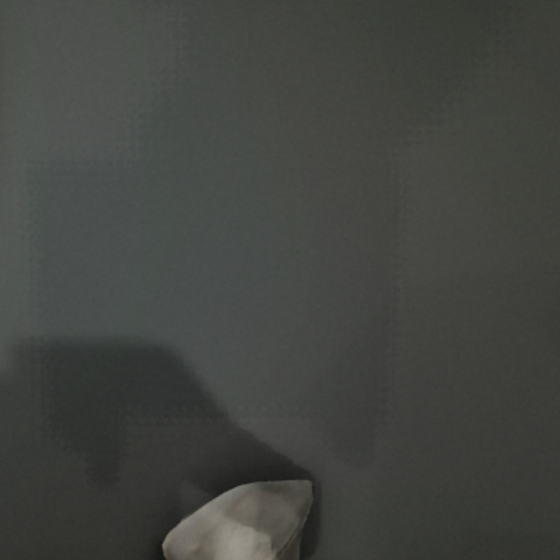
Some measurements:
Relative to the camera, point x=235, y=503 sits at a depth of 11.9 cm.
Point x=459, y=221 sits 11.3 cm from the camera.
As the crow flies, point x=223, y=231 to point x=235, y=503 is 4.0 cm.
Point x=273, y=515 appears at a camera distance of 12.1 cm.
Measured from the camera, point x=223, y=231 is 11.1 cm away.
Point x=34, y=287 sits 11.2 cm from the camera.
